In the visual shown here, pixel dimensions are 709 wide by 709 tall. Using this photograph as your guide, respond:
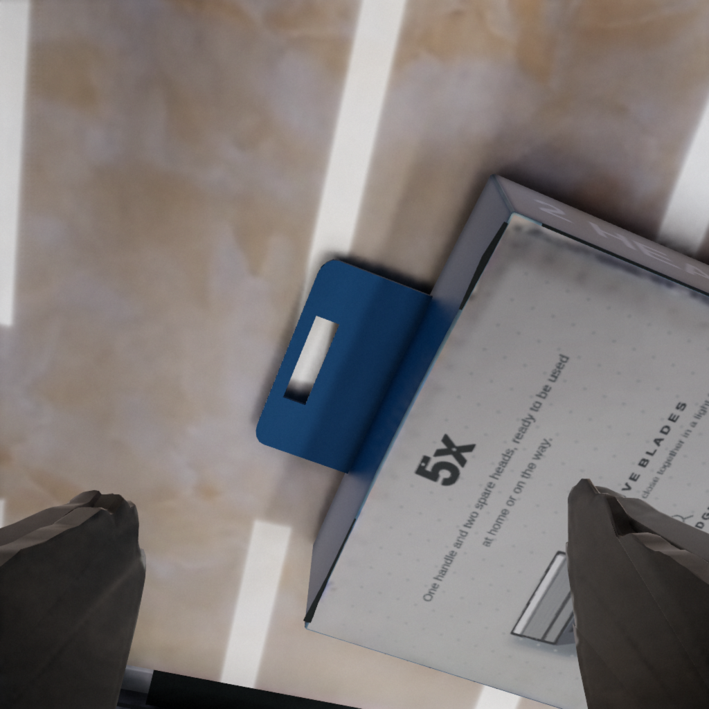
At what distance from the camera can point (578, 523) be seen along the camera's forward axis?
99mm

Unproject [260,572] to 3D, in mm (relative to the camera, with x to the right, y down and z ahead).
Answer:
(-27, 63, 246)

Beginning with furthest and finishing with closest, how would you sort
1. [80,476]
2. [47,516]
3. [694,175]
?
[80,476] → [694,175] → [47,516]

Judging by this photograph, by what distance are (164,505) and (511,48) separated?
5.82 inches

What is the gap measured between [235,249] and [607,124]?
0.296 ft

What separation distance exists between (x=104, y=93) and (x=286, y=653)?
0.550ft

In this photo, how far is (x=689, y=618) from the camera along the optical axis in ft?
0.213

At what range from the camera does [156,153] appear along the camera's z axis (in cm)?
19.6

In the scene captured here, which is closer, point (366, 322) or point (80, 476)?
point (366, 322)

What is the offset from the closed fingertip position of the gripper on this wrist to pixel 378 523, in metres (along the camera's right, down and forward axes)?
(0.006, 0.027, 0.099)

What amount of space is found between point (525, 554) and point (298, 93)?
0.118 meters

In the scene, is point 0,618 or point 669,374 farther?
point 669,374

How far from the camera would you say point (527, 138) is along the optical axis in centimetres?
19.3

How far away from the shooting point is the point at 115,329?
215 mm

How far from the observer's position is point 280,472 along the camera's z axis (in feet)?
0.760

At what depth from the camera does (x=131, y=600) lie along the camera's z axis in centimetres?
10.1

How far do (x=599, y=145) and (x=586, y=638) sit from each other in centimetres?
12.9

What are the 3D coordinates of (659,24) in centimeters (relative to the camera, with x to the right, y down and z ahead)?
(6.5, -7.0, 18.2)

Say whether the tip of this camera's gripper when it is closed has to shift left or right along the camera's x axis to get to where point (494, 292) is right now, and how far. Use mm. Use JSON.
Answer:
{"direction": "right", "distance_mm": 29}

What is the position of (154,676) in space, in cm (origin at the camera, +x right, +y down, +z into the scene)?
(-6.2, 10.0, 26.6)

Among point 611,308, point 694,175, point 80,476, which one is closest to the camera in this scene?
point 611,308

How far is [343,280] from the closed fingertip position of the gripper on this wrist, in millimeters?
108

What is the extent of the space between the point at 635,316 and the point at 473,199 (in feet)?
0.157

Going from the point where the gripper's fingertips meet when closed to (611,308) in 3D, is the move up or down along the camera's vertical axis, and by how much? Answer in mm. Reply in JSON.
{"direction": "up", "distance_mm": 21}

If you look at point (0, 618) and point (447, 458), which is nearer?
point (0, 618)

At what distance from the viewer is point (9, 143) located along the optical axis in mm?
196

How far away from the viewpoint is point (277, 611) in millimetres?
252
